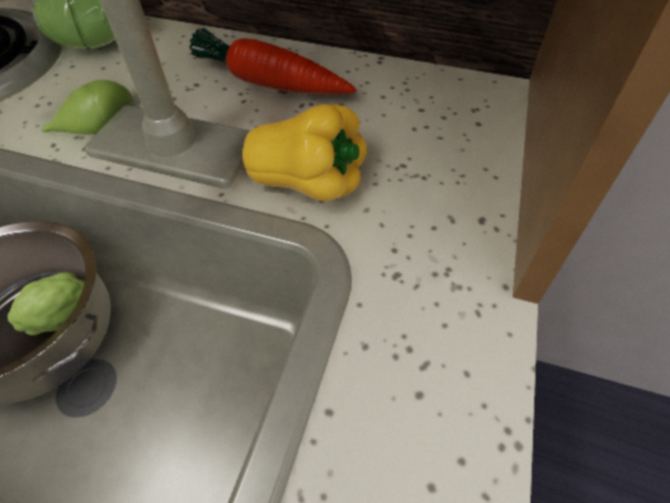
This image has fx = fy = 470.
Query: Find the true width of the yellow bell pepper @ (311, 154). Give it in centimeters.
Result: 4.6
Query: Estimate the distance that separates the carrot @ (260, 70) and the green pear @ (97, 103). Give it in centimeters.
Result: 10.6
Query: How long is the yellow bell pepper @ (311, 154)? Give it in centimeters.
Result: 6.7
